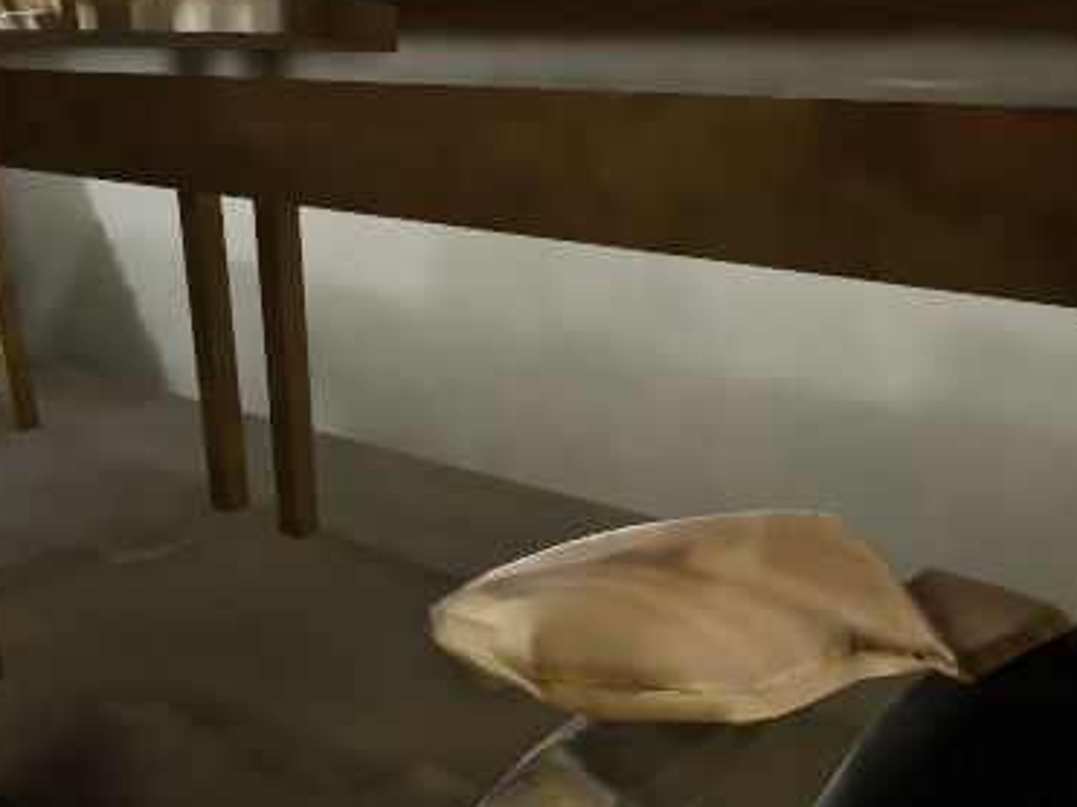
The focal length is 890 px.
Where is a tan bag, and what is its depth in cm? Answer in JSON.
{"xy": [550, 631], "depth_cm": 16.6}
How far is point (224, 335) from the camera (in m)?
1.842
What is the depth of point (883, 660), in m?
0.170
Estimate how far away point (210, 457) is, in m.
1.938
